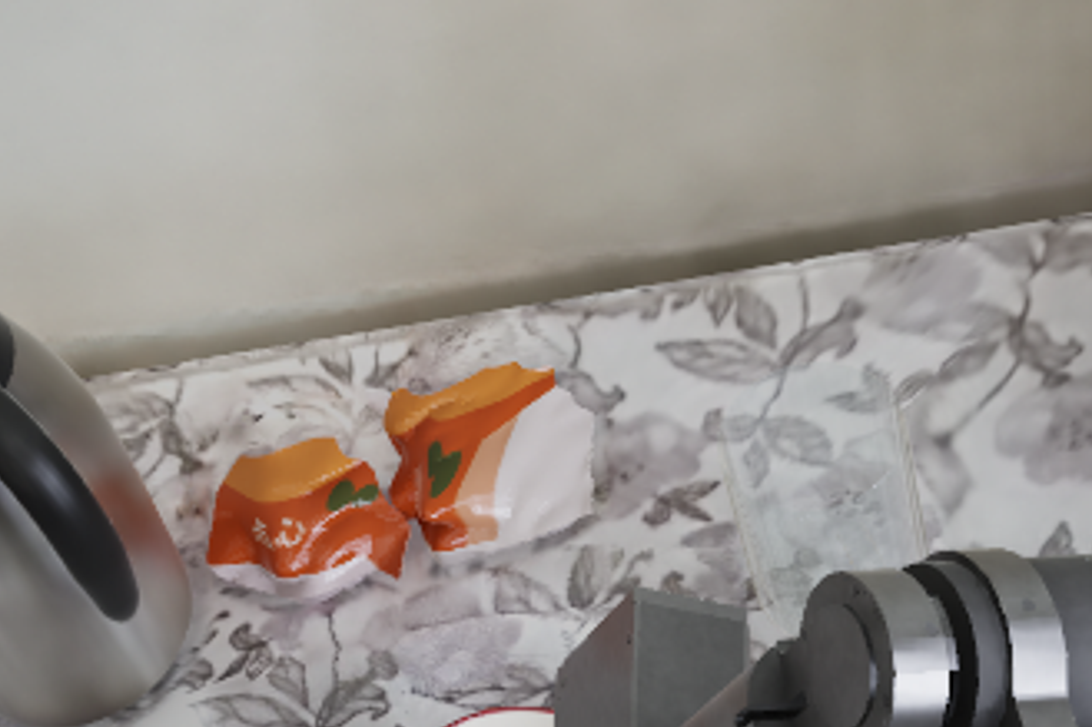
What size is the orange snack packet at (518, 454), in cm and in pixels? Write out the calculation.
Real size ≈ 10.2 cm
Endpoints: (388, 486), (590, 437)
Apparent size = √((590 − 388)² + (486 − 437)²) = 208 px
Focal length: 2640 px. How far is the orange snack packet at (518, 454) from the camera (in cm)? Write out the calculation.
Depth = focal length × real size / apparent size = 2640 × 10.2 / 208 = 129.5 cm
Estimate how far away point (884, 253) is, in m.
1.318
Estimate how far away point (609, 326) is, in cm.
134.6
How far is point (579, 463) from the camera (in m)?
1.291
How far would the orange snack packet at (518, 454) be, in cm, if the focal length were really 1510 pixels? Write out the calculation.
Depth = focal length × real size / apparent size = 1510 × 10.2 / 208 = 74.0 cm
